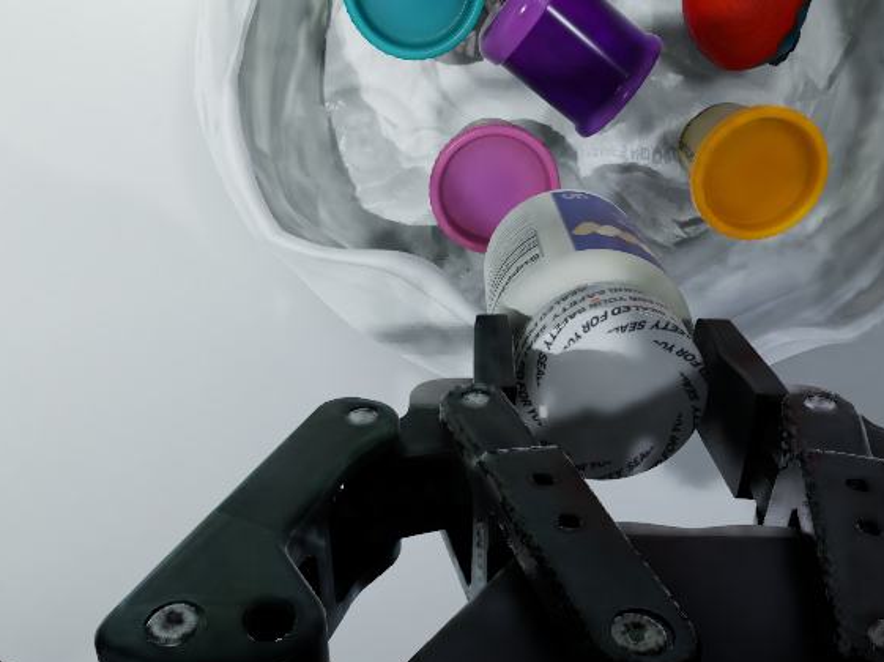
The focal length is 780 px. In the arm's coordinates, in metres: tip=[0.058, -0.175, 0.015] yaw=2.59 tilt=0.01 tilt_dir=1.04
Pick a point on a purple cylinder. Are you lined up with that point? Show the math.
Purple cylinder: at (574, 73)
Going straight down, the gripper lands at: (564, 257)
Offset right in the picture ≈ 0.011 m
Offset up in the picture ≈ 0.040 m
Picture right, in the arm's axes = (cos(yaw), sin(yaw)) = (cos(2.59), sin(2.59)) = (-0.852, 0.524)
Picture up, in the arm's axes = (-sin(yaw), cos(yaw)) = (-0.524, -0.852)
Move = offset right · picture right + offset up · picture up = 0.011 · (-0.852, 0.524) + 0.040 · (-0.524, -0.852) = (-0.030, -0.028) m
Goal = tip + move = (0.058, -0.175) + (-0.030, -0.028) = (0.028, -0.203) m
Length of the move = √((-0.030)² + (-0.028)²) = 0.041 m
Lined up (within 0.02 m)? 0.041 ≥ 0.02, so no
